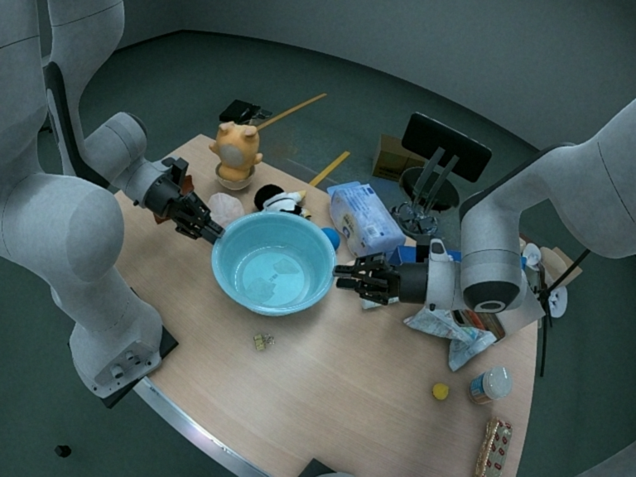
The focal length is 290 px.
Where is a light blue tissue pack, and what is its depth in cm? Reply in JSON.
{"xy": [355, 219], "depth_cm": 66.3}
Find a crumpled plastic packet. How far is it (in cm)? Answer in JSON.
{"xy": [441, 324], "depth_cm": 57.7}
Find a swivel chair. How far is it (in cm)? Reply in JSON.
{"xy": [424, 137], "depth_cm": 91.8}
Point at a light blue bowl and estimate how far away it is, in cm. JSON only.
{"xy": [270, 262], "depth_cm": 64.9}
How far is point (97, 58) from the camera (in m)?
0.256
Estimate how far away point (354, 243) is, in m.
0.687
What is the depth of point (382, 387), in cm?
50.5
